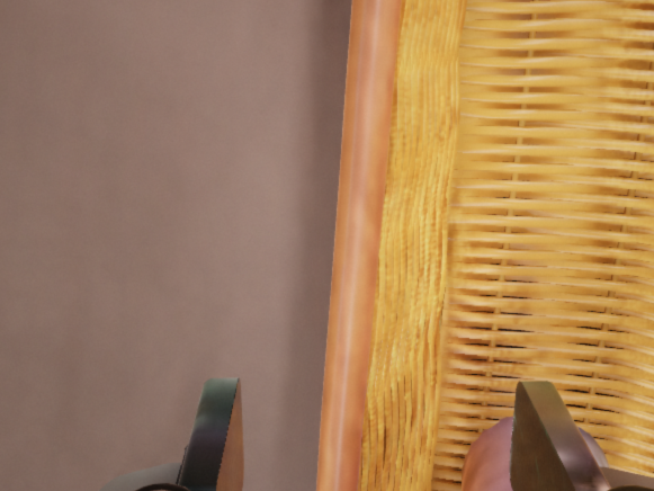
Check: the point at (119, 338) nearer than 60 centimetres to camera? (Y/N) Y
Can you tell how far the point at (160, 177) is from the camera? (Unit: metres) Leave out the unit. 0.278
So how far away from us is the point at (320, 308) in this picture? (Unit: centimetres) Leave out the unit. 28.3
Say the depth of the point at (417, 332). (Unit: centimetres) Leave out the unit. 24.8
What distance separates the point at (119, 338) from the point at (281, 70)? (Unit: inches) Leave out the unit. 4.5
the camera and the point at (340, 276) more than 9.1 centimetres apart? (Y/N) Y
